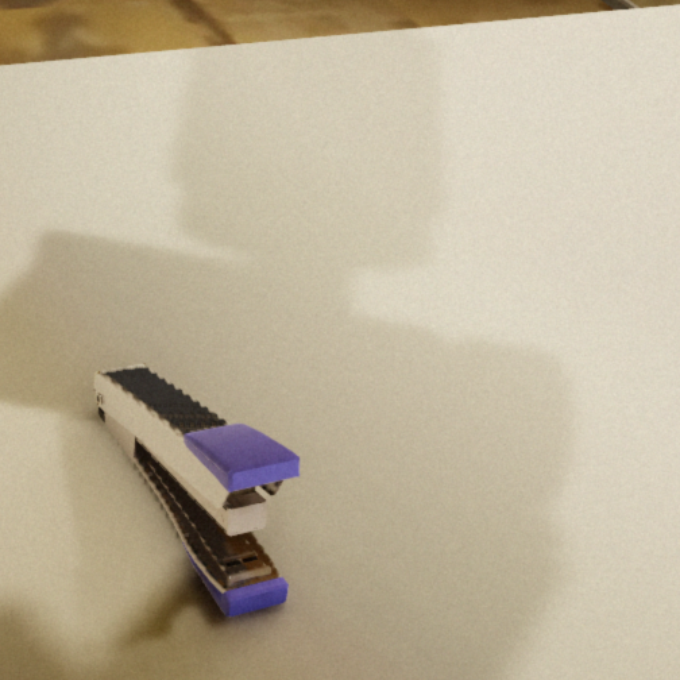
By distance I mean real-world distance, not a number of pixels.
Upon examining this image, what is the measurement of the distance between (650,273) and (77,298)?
20.5cm

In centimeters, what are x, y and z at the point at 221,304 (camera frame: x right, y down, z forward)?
(-3.8, -1.1, 55.8)

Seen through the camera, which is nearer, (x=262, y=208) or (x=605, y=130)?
(x=262, y=208)

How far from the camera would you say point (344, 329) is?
55.6 cm

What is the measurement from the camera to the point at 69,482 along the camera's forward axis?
472mm

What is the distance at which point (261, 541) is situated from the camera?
0.463m

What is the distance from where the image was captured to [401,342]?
1.820 ft

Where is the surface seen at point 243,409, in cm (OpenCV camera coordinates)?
(-2.8, 2.0, 51.2)

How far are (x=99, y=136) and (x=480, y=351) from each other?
0.175 m

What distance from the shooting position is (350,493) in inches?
19.14

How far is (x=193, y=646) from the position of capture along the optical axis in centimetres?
42.7

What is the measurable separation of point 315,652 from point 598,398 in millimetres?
155

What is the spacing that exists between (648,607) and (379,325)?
0.142 m

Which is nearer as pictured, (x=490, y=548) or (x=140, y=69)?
(x=490, y=548)

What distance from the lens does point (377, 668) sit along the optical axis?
43.0cm

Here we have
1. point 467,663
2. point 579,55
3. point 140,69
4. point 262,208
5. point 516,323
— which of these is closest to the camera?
point 467,663

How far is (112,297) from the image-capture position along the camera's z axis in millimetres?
551

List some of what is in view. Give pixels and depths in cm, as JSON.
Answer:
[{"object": "purple-tipped stapler", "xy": [172, 433], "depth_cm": 45.0}]
